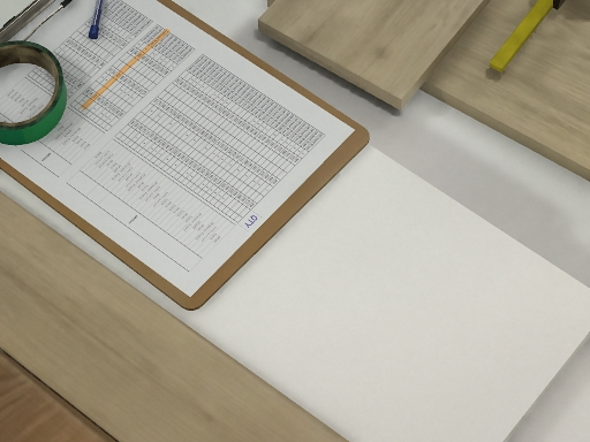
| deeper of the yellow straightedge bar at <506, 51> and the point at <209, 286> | yellow straightedge bar at <506, 51> |
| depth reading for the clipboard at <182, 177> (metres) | 1.3 |
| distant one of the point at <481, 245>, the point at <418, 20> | point at <418, 20> |
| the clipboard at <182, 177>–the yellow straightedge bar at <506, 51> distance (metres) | 0.4 |
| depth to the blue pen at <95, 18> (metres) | 1.4 |
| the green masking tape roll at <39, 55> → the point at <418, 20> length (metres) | 0.4 |
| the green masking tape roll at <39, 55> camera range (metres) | 1.3 |
